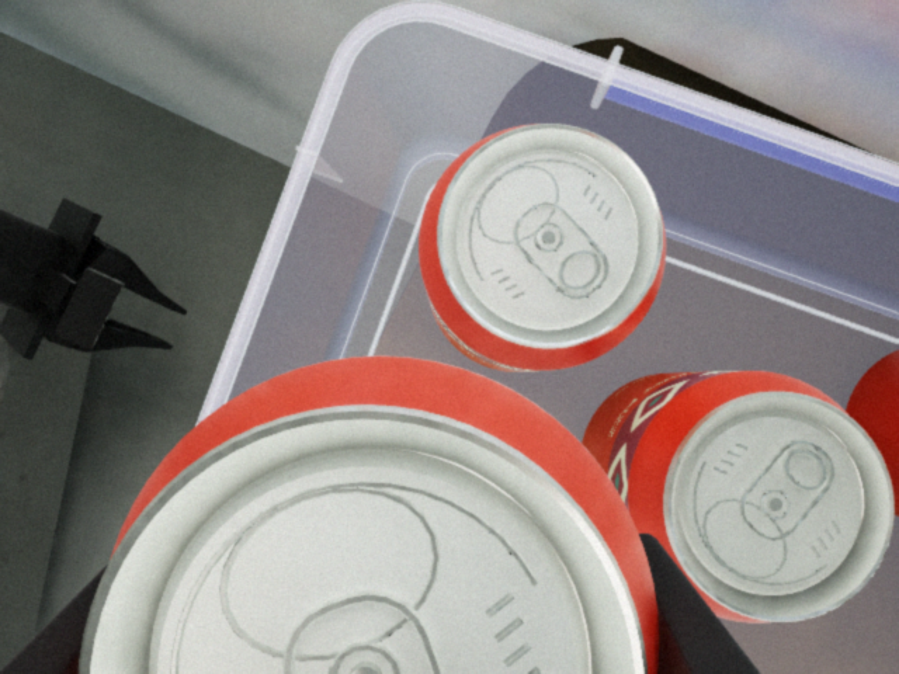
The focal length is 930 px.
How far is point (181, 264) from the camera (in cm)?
109.1
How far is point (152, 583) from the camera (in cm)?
9.5
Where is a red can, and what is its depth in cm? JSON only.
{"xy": [517, 267], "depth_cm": 22.8}
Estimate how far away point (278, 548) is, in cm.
9.3
